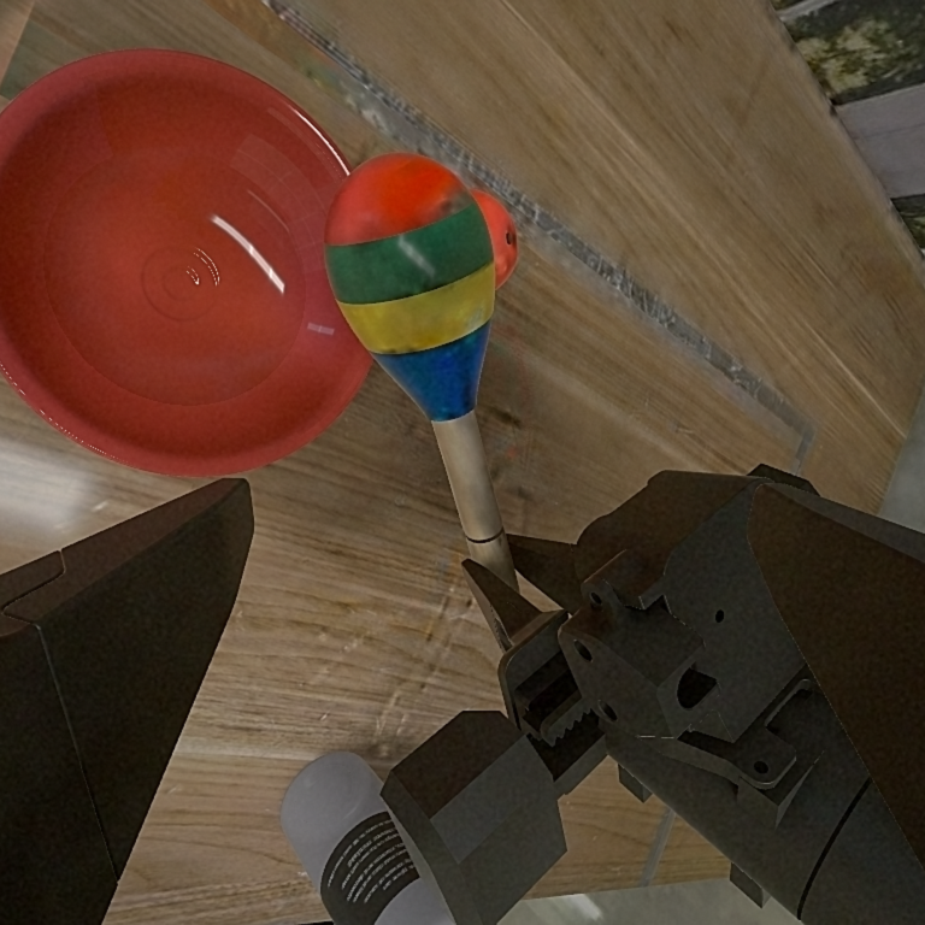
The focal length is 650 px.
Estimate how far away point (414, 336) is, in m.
0.201
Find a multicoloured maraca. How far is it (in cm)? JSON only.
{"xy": [410, 214], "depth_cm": 18.5}
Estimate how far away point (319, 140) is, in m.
0.278
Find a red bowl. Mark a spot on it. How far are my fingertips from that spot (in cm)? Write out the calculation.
Where the fingertips would meet: at (502, 510), depth ≈ 11.2 cm
Red bowl: at (123, 323), depth ≈ 29.0 cm
Forward = object depth − fingertip depth = 29.0 − 11.2 = 17.8 cm
Right of the fingertips ≈ -15.3 cm
Down from the fingertips ≈ -7.0 cm
Distance = √(forward² + right² + down²) = √(17.8² + (-15.3)² + (-7.0)²) = 24.5 cm
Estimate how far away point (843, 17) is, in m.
0.506
